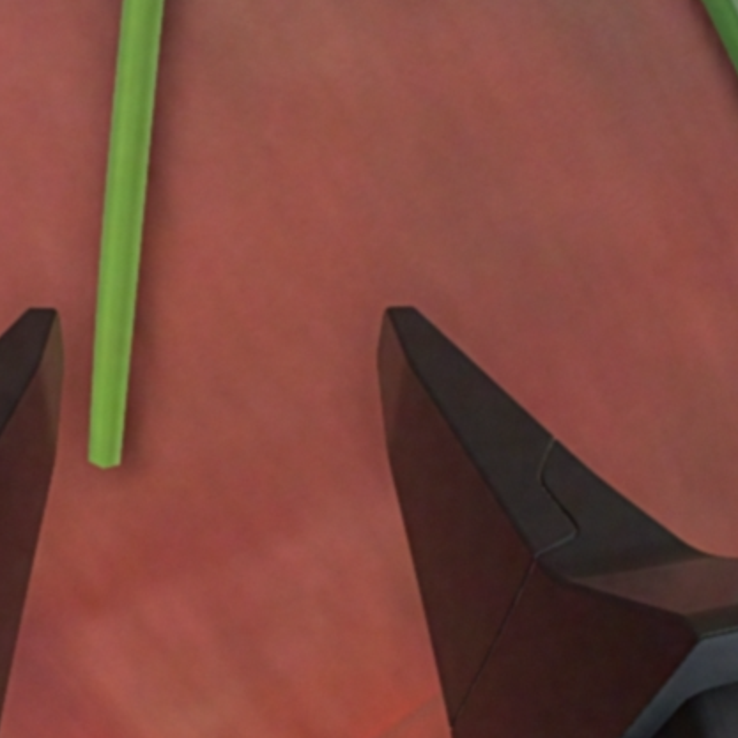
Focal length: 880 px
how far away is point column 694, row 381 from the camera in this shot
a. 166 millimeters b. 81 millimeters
a.
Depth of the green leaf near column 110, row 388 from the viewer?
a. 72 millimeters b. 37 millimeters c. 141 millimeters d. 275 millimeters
c.
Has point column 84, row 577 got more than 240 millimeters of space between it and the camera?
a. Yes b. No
b.
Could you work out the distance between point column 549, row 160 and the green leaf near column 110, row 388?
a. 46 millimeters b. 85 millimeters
b.
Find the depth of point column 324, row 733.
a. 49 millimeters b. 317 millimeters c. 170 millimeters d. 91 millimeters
c.
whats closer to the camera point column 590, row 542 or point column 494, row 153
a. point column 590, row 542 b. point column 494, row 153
a.
